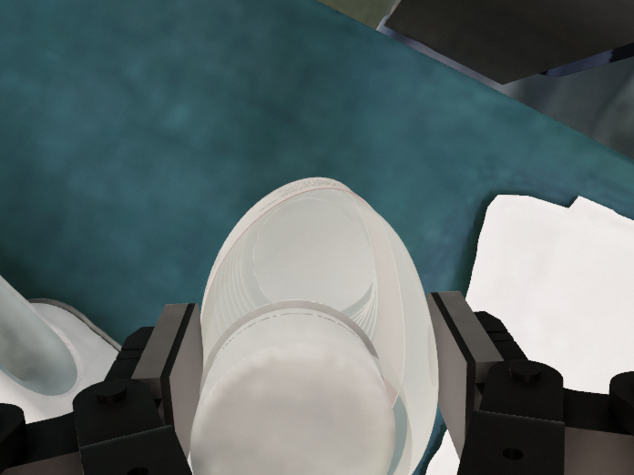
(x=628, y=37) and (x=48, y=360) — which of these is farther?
(x=628, y=37)

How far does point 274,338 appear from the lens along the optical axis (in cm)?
10.3

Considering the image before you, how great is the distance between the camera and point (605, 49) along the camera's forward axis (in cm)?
48.5

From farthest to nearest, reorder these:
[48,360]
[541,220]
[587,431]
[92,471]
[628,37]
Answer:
1. [628,37]
2. [541,220]
3. [48,360]
4. [587,431]
5. [92,471]

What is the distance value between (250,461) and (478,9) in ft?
1.620

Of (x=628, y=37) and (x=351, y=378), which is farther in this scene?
(x=628, y=37)

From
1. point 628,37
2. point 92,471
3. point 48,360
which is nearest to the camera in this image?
point 92,471

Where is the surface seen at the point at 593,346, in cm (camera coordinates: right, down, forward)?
(14.0, 5.5, 35.4)

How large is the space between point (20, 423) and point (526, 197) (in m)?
0.294

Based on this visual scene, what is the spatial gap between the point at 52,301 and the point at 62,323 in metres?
0.021

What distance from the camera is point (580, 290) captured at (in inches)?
13.87

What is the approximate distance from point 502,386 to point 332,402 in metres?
0.029

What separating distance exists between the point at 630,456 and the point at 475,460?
0.121 feet

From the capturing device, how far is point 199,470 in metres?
0.101

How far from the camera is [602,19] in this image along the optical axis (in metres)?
0.435

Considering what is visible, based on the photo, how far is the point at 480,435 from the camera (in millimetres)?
90

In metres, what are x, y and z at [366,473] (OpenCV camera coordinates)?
(0.007, 0.034, 0.102)

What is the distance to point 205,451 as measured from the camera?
10.1 centimetres

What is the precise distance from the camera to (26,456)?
0.351 feet

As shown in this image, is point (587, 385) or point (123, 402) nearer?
point (123, 402)

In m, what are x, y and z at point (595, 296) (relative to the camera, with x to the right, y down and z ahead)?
(0.141, 0.030, 0.353)

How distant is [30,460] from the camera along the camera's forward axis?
0.106 m

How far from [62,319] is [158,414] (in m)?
0.259
